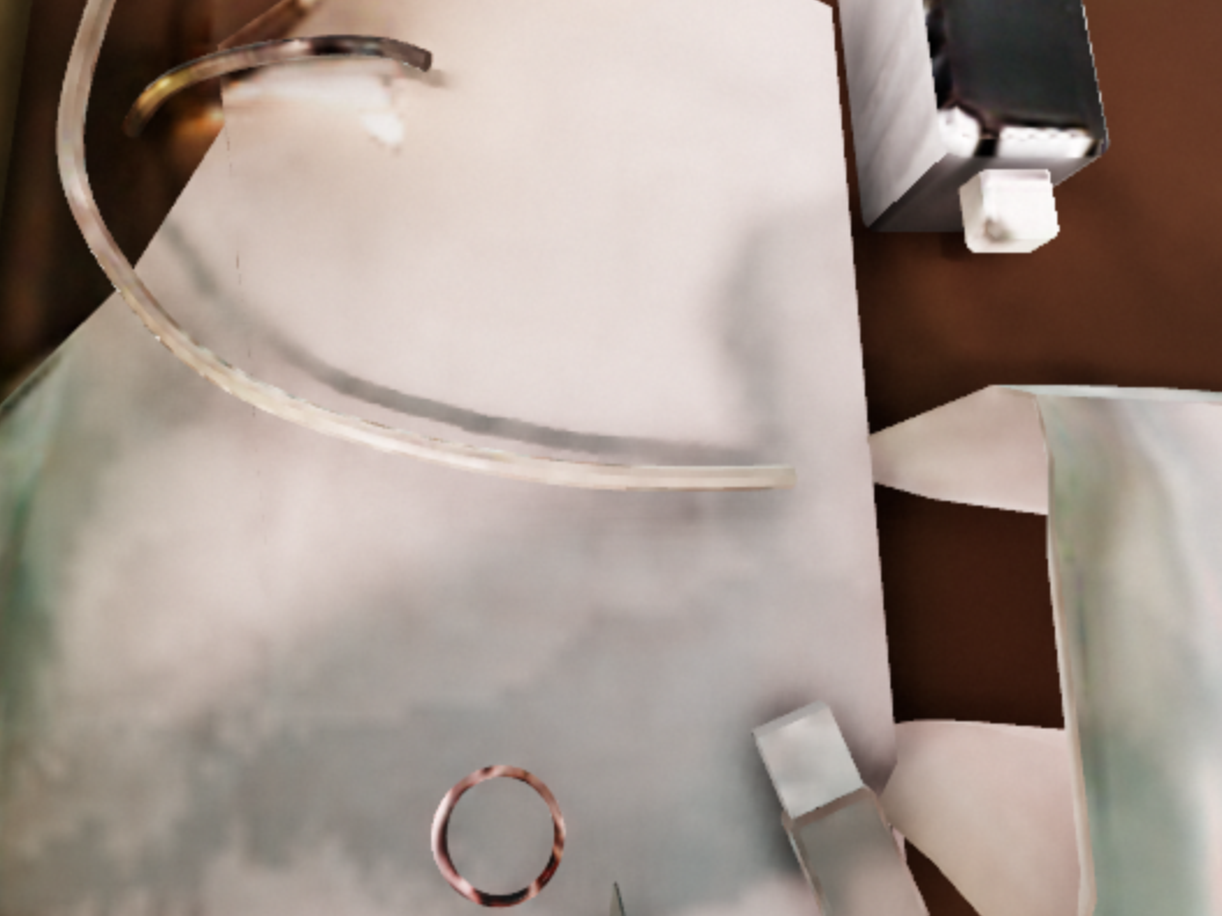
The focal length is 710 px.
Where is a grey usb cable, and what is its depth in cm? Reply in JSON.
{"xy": [854, 914], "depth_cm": 10.2}
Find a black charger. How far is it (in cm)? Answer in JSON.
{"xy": [963, 110], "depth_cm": 11.3}
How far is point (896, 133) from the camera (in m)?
0.129
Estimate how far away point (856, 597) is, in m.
0.119
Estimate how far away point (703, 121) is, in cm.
13.7
